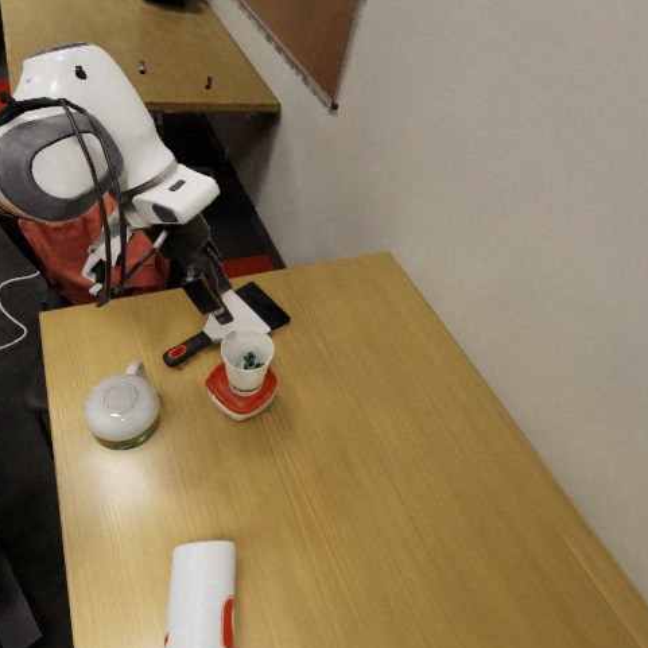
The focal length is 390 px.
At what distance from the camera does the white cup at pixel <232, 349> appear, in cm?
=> 69.6
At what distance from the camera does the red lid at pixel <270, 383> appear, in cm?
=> 74.4
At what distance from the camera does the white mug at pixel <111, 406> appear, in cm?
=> 64.1
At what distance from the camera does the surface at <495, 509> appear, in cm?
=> 78.7
